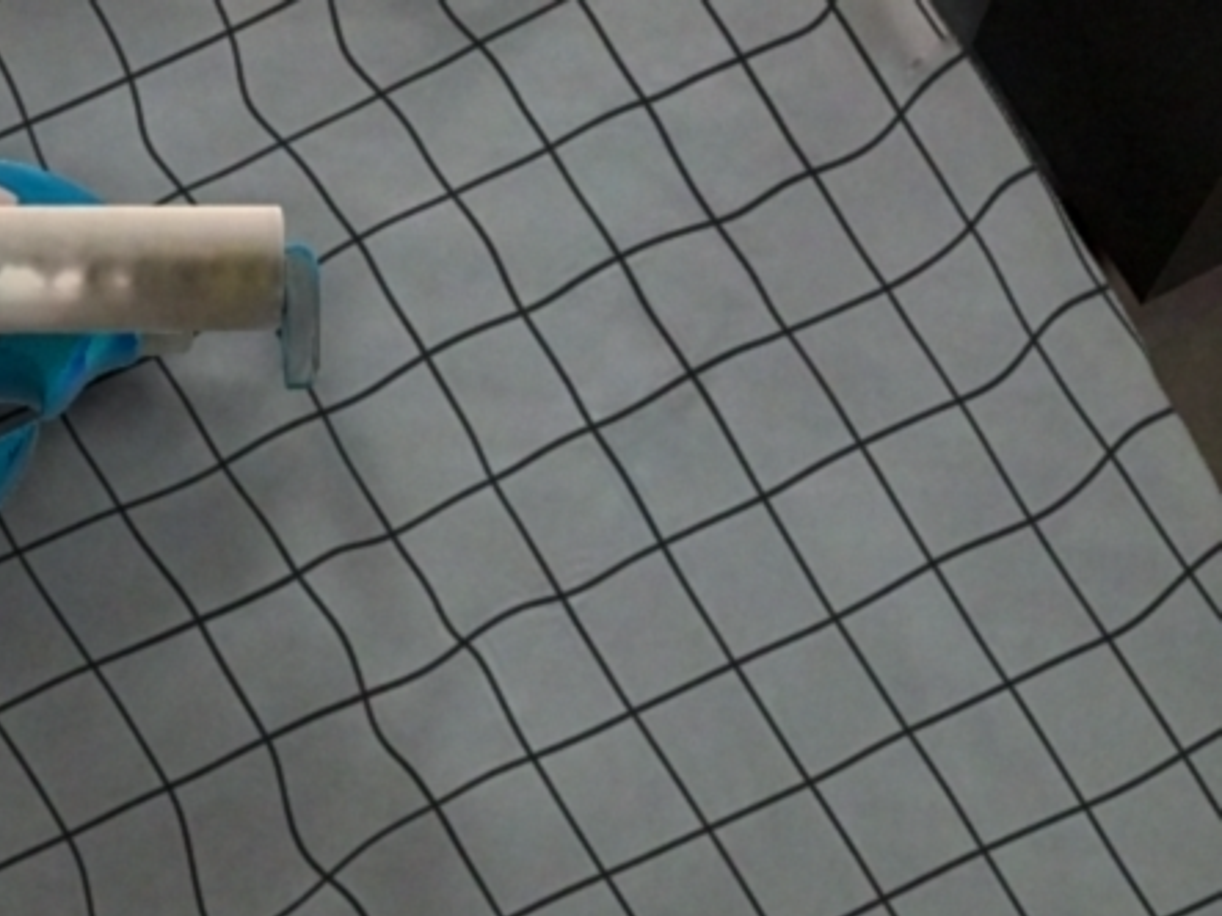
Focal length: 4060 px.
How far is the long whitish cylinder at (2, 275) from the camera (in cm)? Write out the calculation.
Real span: about 4.0 cm
Opposite edges: (2, 207), (2, 333)
Span in the image = 333 - 207 = 126 px
Depth = focal length * real span / span in the image = 4060 * 4.0 / 126 = 128.9 cm
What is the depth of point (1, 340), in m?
1.314
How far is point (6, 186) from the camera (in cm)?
132.6
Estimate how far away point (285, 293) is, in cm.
134.0
